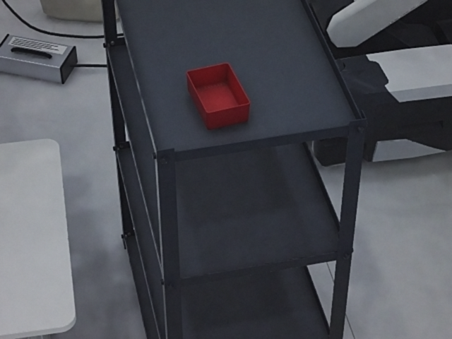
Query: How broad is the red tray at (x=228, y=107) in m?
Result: 0.09
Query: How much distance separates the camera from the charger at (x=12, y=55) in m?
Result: 3.86
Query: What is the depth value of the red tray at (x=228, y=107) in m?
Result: 2.15
